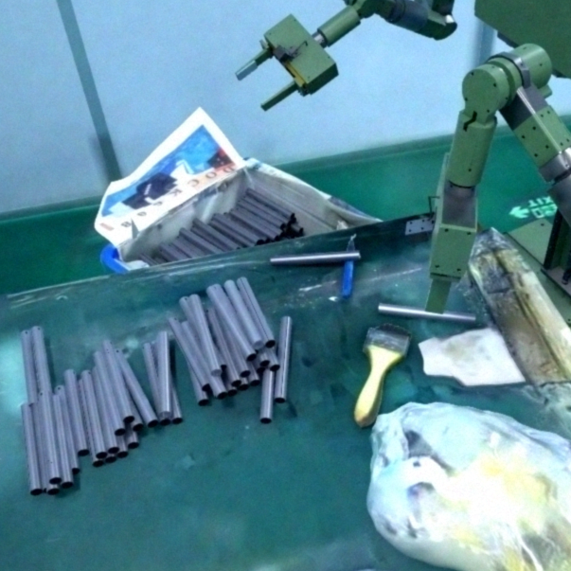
> Could you check which is nearer to the camera, the plastic bag at 546,524 or the grey rod at 250,326?
plastic bag
> Estimate the real-world distance between the grey rod at 250,326 and pixel 314,448. Use millimetres. Digits only.
188
> Is distance camera to pixel 218,406 smaller than 1600 mm? (yes/no)
Yes
